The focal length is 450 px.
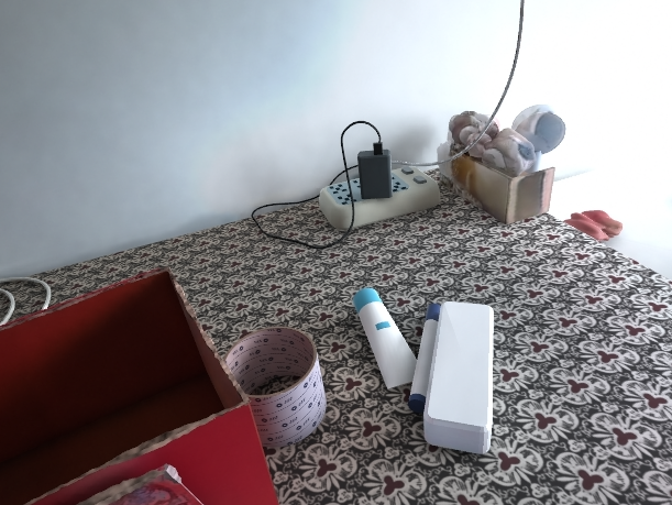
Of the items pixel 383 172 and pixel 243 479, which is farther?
pixel 383 172

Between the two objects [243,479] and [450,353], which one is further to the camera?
[450,353]

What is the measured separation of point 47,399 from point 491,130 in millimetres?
630

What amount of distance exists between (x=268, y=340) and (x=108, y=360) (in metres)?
0.137

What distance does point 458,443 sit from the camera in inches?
13.03

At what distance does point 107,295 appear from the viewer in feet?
1.174

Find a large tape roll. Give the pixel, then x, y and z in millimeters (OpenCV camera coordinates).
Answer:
(284, 420), at (-39, 128, 341)

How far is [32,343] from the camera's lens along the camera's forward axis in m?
0.343

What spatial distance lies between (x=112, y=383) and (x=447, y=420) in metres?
0.284

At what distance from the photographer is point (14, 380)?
34.7 centimetres

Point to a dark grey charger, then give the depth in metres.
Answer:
(373,187), 0.627 metres

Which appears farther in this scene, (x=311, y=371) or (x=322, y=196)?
(x=322, y=196)

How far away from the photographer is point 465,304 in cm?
43.0

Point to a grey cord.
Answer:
[513, 72]

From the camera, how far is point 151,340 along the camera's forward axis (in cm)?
39.2

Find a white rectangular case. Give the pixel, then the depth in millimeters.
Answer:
[463, 421], 323 millimeters

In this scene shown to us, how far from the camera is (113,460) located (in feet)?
0.718

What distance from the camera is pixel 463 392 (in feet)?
1.130

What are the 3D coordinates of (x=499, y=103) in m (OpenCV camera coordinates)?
(0.205, -0.186, 0.561)

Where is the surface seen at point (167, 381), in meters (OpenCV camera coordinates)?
(-0.157, 0.120, 0.416)

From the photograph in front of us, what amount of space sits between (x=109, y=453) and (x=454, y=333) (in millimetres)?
308
